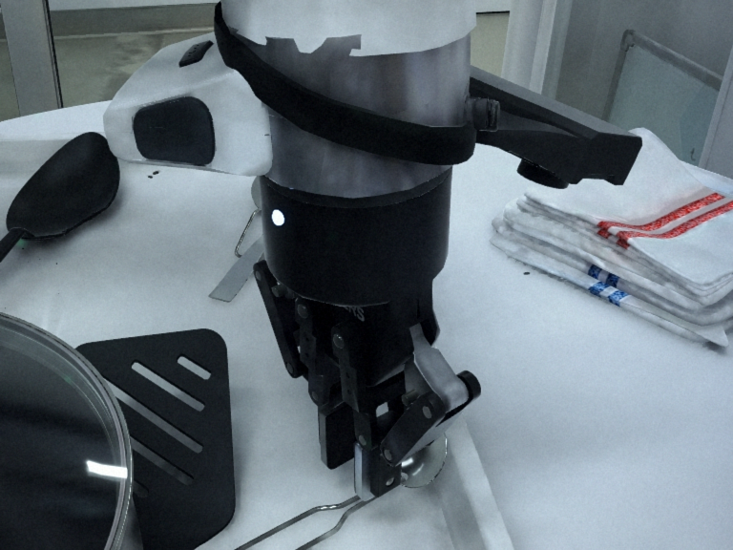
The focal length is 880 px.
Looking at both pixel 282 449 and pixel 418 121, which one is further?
pixel 282 449

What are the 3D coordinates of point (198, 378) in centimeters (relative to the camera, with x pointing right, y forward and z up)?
(-8.7, 45.6, -5.4)

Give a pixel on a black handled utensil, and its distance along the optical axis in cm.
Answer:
[74, 181], 68.1 cm

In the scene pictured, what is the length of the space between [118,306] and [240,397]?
0.12 metres

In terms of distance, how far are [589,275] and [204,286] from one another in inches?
10.52

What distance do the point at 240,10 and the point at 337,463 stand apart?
237 millimetres

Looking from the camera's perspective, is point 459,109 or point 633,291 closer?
point 459,109

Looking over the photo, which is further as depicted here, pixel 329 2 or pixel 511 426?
pixel 511 426

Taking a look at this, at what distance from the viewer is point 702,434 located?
501 millimetres

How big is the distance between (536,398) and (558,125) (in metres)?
0.23

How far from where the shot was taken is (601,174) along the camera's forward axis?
344mm

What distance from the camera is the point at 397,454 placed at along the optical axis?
369 millimetres

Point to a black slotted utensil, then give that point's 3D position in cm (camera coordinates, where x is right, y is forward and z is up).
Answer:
(211, 493), at (-7.5, 42.9, -10.6)

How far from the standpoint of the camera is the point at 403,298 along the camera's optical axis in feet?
1.10

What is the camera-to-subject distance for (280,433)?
1.574 ft

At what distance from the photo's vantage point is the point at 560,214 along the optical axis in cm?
61.2

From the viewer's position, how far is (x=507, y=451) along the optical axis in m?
0.48

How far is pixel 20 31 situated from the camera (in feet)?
4.71

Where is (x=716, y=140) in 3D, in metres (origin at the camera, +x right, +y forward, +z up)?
(0.413, 1.039, 0.158)
